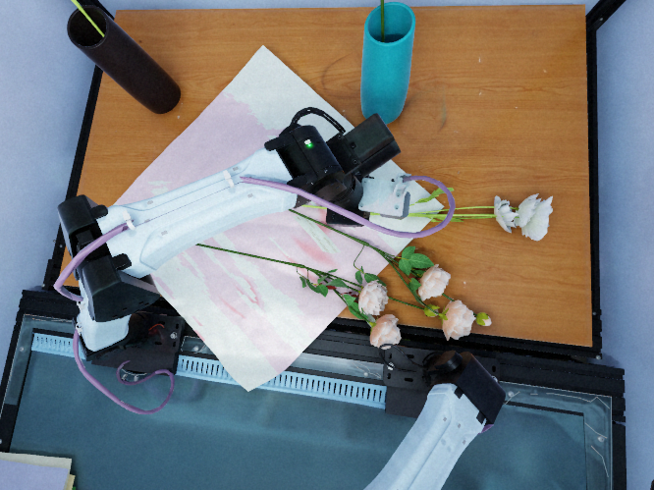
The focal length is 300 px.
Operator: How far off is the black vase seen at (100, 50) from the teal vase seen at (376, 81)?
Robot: Approximately 48.6 centimeters.
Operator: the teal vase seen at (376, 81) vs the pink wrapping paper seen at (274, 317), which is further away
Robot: The pink wrapping paper.
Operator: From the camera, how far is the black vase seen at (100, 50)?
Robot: Approximately 51.0 centimeters.
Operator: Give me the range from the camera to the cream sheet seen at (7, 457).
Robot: Approximately 62.4 centimeters.
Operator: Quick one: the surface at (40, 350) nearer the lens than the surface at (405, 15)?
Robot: No.
